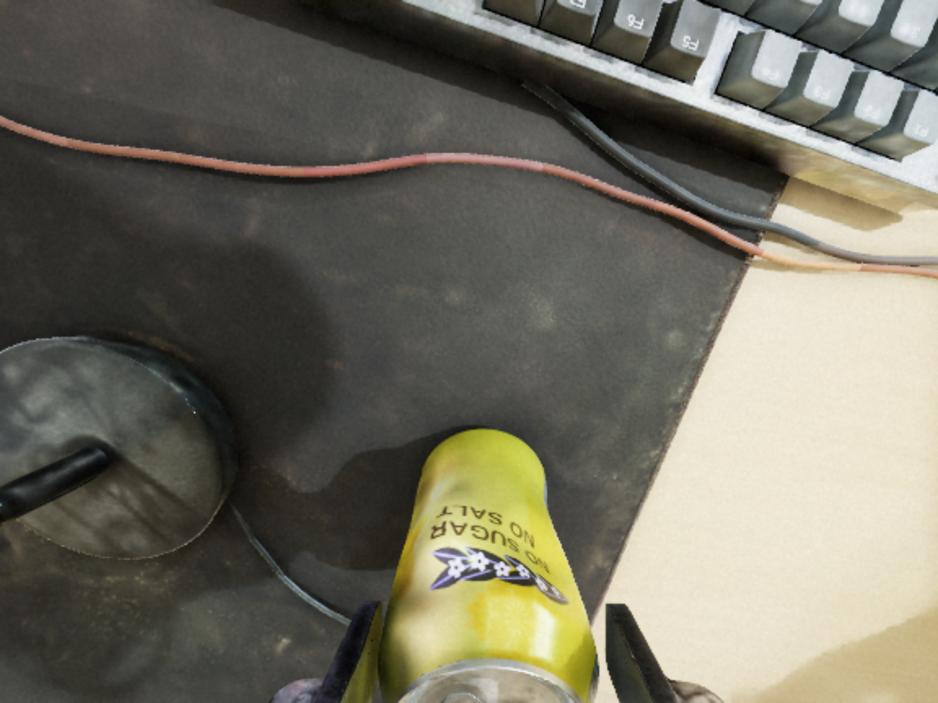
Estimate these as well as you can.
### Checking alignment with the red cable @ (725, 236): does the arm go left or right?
Right.

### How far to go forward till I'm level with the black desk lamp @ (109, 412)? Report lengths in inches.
1.8 in.

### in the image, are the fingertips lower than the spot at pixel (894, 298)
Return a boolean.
True.

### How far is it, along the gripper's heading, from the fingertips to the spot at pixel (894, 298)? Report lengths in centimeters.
5.5 cm.

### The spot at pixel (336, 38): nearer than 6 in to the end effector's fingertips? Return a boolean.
False

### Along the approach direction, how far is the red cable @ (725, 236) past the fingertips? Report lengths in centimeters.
3.6 cm.

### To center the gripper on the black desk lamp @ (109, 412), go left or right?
Left.

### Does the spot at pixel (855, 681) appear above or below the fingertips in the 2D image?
Below.

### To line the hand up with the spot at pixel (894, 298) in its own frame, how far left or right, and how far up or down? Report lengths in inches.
Right: 7.8 in / up: 4.5 in.

